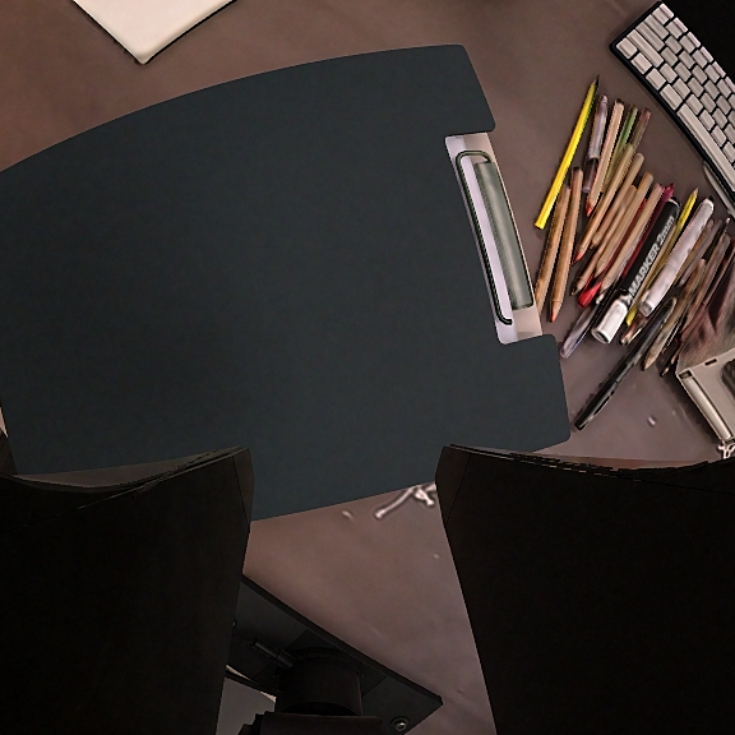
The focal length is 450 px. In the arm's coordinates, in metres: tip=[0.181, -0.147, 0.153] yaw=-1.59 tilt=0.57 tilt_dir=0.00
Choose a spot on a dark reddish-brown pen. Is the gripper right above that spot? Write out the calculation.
Dark reddish-brown pen: pixel (712, 285)
Where the gripper would land: (336, 387)
Gap right in the image ≈ 0.328 m
Gap up in the image ≈ 0.076 m
Image right, in the arm's axes = (cos(yaw), sin(yaw)) = (cos(-1.59), sin(-1.59)) = (-0.019, -1.000)
Image up, in the arm's axes = (-sin(yaw), cos(yaw)) = (1.000, -0.019)
Move = gap right × image right + gap up × image up = 0.328 × (-0.019, -1.000) + 0.076 × (1.000, -0.019) = (0.070, -0.329) m
Target = tip + move = (0.181, -0.147) + (0.070, -0.329) = (0.251, -0.476) m
Length of the move = √(0.070² + (-0.329)²) = 0.336 m
Lined up (within 0.02 m)? 0.336 ≥ 0.02, so no
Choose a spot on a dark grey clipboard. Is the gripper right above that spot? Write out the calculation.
Dark grey clipboard: pixel (289, 212)
Where the gripper would land: (336, 387)
Gap right in the image ≈ -0.024 m
Gap up in the image ≈ 0.088 m
Image right, in the arm's axes = (cos(yaw), sin(yaw)) = (cos(-1.59), sin(-1.59)) = (-0.019, -1.000)
Image up, in the arm's axes = (-sin(yaw), cos(yaw)) = (1.000, -0.019)
Move = gap right × image right + gap up × image up = -0.024 × (-0.019, -1.000) + 0.088 × (1.000, -0.019) = (0.088, 0.022) m
Target = tip + move = (0.181, -0.147) + (0.088, 0.022) = (0.269, -0.125) m
Length of the move = √(0.088² + 0.022²) = 0.091 m
Lined up (within 0.02 m)? 0.091 ≥ 0.02, so no
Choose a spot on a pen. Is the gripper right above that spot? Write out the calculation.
Pen: pixel (645, 341)
Where the gripper would land: (336, 387)
Gap right in the image ≈ 0.241 m
Gap up in the image ≈ 0.026 m
Image right, in the arm's axes = (cos(yaw), sin(yaw)) = (cos(-1.59), sin(-1.59)) = (-0.019, -1.000)
Image up, in the arm's axes = (-sin(yaw), cos(yaw)) = (1.000, -0.019)
Move = gap right × image right + gap up × image up = 0.241 × (-0.019, -1.000) + 0.026 × (1.000, -0.019) = (0.021, -0.241) m
Target = tip + move = (0.181, -0.147) + (0.021, -0.241) = (0.202, -0.388) m
Length of the move = √(0.021² + (-0.241)²) = 0.242 m
Lined up (within 0.02 m)? 0.242 ≥ 0.02, so no
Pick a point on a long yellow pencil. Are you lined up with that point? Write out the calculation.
Long yellow pencil: pixel (549, 204)
Where the gripper would land: (336, 387)
Gap right in the image ≈ 0.157 m
Gap up in the image ≈ 0.124 m
Image right, in the arm's axes = (cos(yaw), sin(yaw)) = (cos(-1.59), sin(-1.59)) = (-0.019, -1.000)
Image up, in the arm's axes = (-sin(yaw), cos(yaw)) = (1.000, -0.019)
Move = gap right × image right + gap up × image up = 0.157 × (-0.019, -1.000) + 0.124 × (1.000, -0.019) = (0.121, -0.159) m
Target = tip + move = (0.181, -0.147) + (0.121, -0.159) = (0.302, -0.306) m
Length of the move = √(0.121² + (-0.159)²) = 0.200 m
Lined up (within 0.02 m)? 0.200 ≥ 0.02, so no
